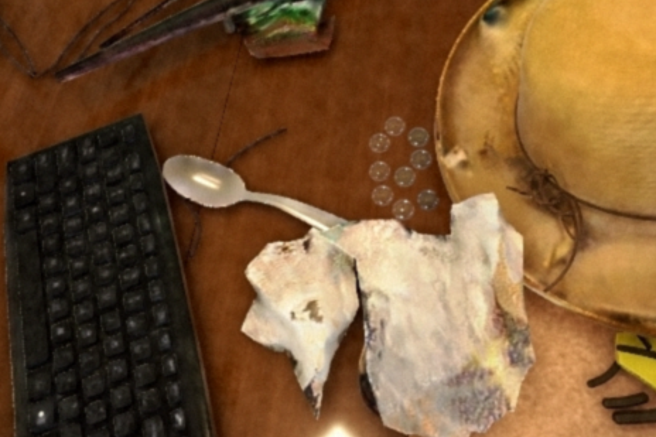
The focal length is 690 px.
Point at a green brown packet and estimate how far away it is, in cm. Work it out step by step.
Pixel: (273, 38)
Edge pixels: (244, 42), (323, 16)
Size in pixels = √((323 − 244)² + (42 − 16)²) = 83 px
True size ≈ 7.5 cm
Distance from the camera = focal length × true size ÷ size in pixels = 690 × 7.5 ÷ 83 = 62.3 cm
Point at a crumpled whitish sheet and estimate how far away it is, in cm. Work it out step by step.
Pixel: (417, 323)
Edge pixels: (419, 233), (487, 428)
Size in pixels = √((487 − 419)² + (428 − 233)²) = 207 px
True size ≈ 14.0 cm
Distance from the camera = focal length × true size ÷ size in pixels = 690 × 14.0 ÷ 207 = 46.7 cm
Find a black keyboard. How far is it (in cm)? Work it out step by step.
Pixel: (86, 226)
Edge pixels: (14, 405), (203, 367)
Size in pixels = √((203 − 14)² + (405 − 367)²) = 193 px
True size ≈ 14.0 cm
Distance from the camera = focal length × true size ÷ size in pixels = 690 × 14.0 ÷ 193 = 50.1 cm
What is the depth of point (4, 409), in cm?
49.3
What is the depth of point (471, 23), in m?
0.55
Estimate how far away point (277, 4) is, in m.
0.62
